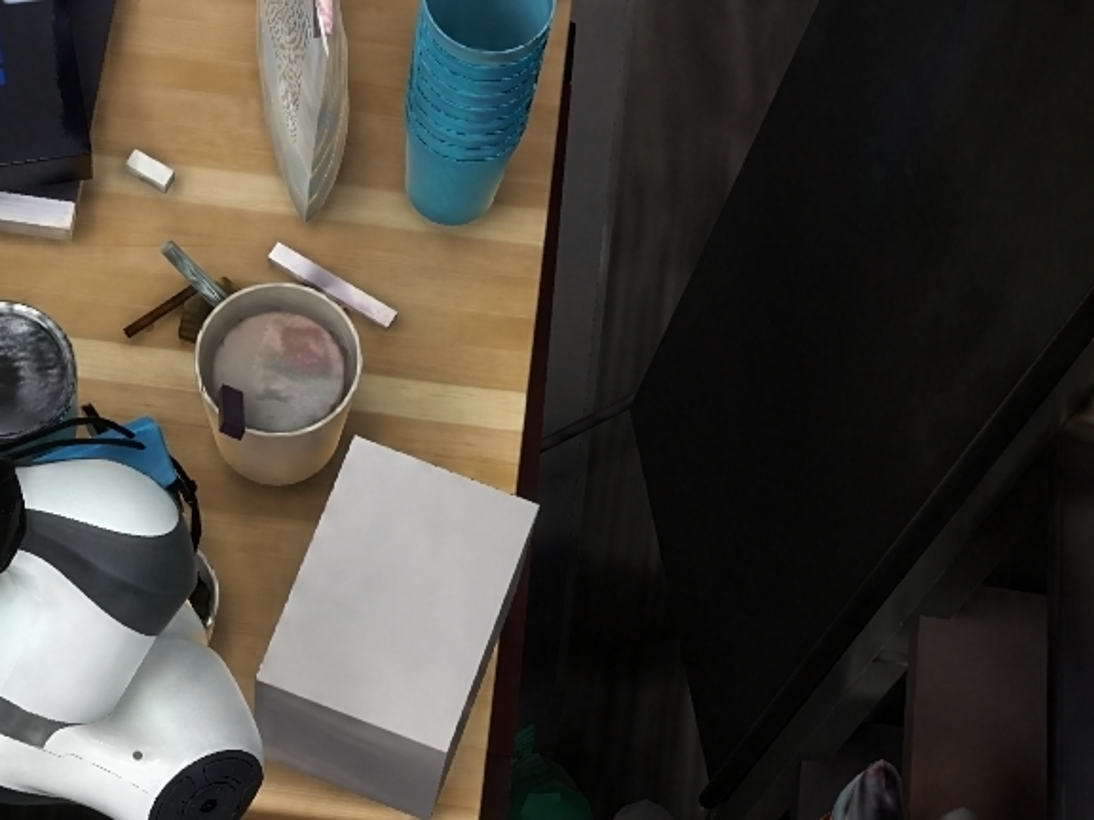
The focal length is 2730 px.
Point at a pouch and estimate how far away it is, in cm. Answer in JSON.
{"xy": [321, 111], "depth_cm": 163.7}
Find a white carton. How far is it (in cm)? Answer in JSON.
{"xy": [420, 585], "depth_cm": 154.4}
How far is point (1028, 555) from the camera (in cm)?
197.9
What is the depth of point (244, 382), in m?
1.639
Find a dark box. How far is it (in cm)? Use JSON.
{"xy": [27, 179], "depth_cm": 175.2}
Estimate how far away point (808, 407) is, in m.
2.185
